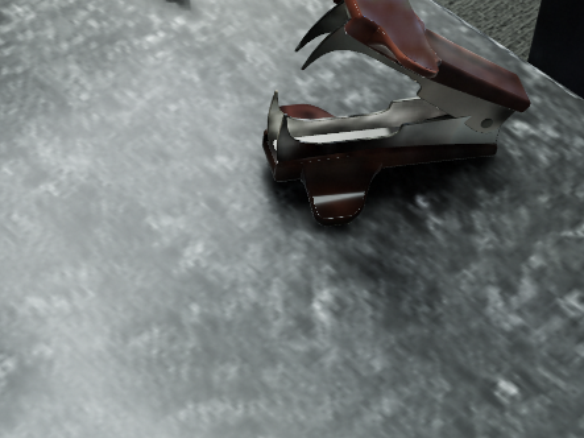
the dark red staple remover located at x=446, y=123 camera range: 40.6 cm
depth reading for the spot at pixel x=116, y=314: 37.8 cm
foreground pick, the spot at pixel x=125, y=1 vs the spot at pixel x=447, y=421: the spot at pixel x=447, y=421
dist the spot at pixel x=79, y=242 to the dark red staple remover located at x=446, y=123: 8.5 cm
